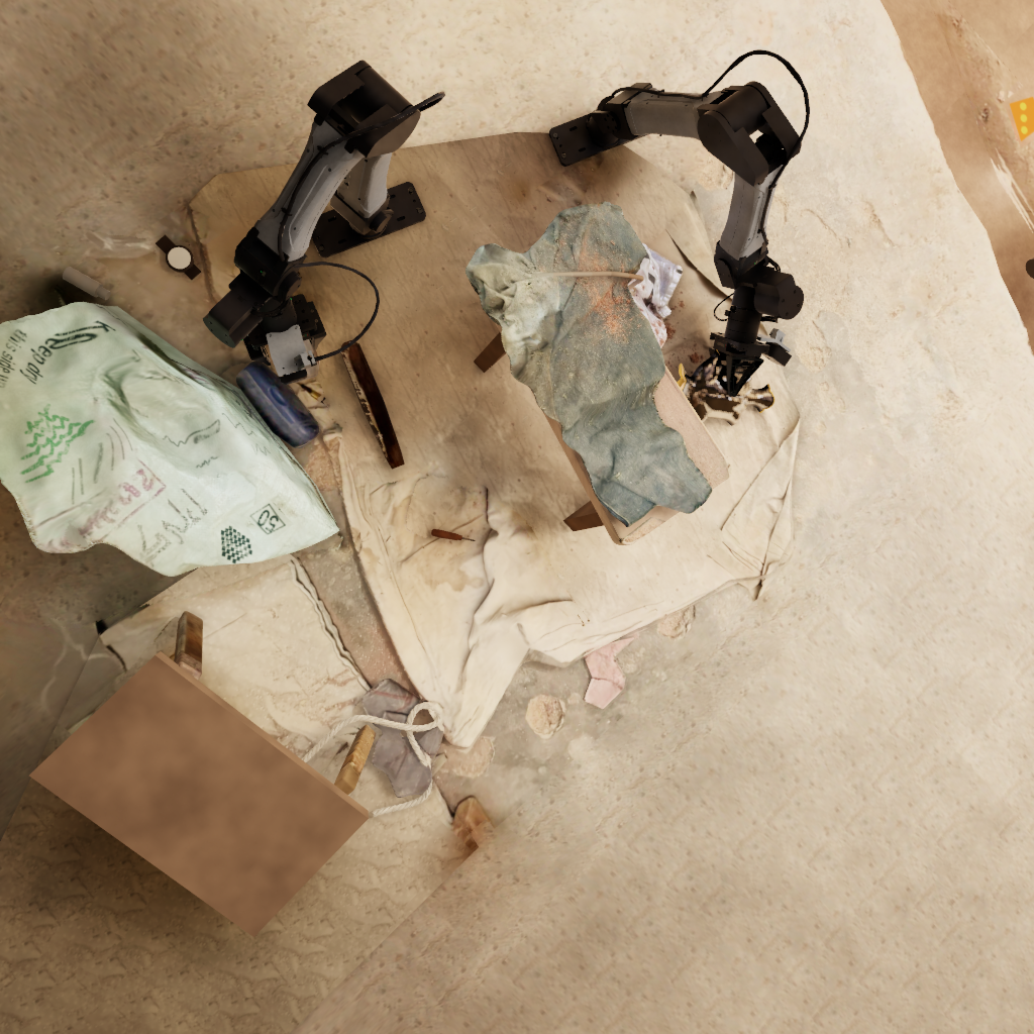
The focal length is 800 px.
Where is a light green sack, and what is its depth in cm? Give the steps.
Pixel: (72, 406)
Edges: (170, 344), (170, 576)
Apparent span = 576 − 344 = 232 px
Actual span ≈ 38.1 cm
Distance = focal length × actual span / apparent span = 800 × 38.1 / 232 = 131.4 cm
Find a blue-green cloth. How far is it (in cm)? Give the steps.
Pixel: (549, 320)
Edges: (543, 234), (669, 508)
Apparent span = √((669 − 543)² + (508 − 234)²) = 302 px
Actual span ≈ 45.0 cm
Distance = focal length × actual span / apparent span = 800 × 45.0 / 302 = 119.2 cm
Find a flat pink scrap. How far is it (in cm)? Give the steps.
Pixel: (606, 678)
Edges: (596, 706), (609, 643)
Apparent span = √((609 − 596)² + (706 − 643)²) = 64 px
Actual span ≈ 11.9 cm
Distance = focal length × actual span / apparent span = 800 × 11.9 / 64 = 148.8 cm
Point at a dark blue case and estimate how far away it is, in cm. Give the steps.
Pixel: (273, 395)
Edges: (246, 365), (307, 443)
Apparent span = √((307 − 246)² + (443 − 365)²) = 99 px
Actual span ≈ 16.0 cm
Distance = focal length × actual span / apparent span = 800 × 16.0 / 99 = 129.3 cm
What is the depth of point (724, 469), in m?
1.27
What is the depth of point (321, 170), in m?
0.99
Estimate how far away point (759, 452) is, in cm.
153.5
